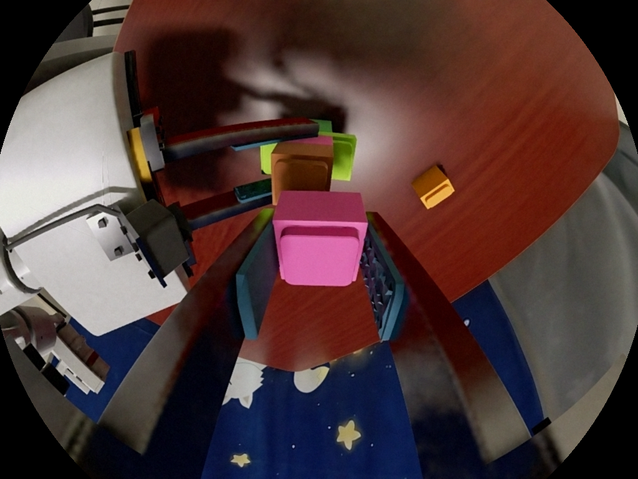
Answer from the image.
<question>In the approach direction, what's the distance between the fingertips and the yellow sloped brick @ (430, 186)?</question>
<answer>Along the tool axis, the yellow sloped brick @ (430, 186) sits beyond the tool tip by 9.8 centimeters.</answer>
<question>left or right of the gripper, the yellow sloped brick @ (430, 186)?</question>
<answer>The lateral correction needed for the yellow sloped brick @ (430, 186) is to the right.</answer>
